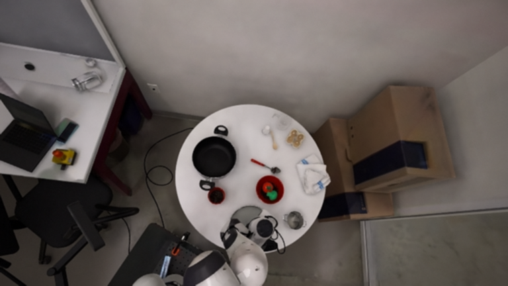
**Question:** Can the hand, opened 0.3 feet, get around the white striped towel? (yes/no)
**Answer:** no

